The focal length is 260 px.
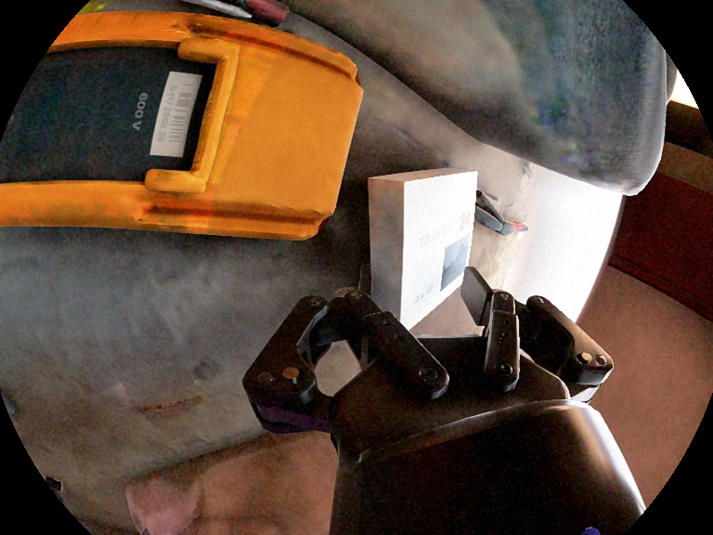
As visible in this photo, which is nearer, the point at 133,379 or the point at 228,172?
the point at 228,172

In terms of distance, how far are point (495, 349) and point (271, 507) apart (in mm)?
181

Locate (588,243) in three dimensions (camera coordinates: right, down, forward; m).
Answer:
(0.691, -0.071, 0.558)

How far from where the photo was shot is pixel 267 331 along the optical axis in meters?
0.153

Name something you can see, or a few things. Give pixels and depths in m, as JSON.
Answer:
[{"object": "white box", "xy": [416, 217], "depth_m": 0.121}, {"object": "orange multimeter", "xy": [207, 94], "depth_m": 0.063}]

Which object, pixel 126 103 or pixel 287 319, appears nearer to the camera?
pixel 126 103

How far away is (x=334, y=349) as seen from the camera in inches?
7.35

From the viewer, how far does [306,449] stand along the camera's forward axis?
0.161m

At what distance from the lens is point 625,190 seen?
0.288 ft

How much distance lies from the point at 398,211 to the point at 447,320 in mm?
174

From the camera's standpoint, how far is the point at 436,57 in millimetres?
74

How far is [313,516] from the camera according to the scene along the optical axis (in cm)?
11.0

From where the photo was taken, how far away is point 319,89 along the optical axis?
80mm

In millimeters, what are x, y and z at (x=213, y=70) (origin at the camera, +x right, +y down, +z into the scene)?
(-48, -66, 60)

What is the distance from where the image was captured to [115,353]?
10.3 cm

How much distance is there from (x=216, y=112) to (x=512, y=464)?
10.6cm

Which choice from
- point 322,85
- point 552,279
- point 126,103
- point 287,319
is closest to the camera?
point 126,103

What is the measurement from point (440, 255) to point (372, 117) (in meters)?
0.092
